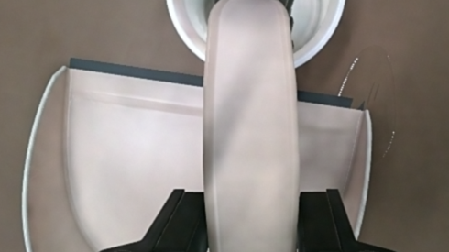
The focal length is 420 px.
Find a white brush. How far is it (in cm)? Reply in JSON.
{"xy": [246, 63], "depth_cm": 15.5}
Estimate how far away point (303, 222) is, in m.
0.14
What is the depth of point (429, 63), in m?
0.30
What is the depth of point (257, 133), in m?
0.15
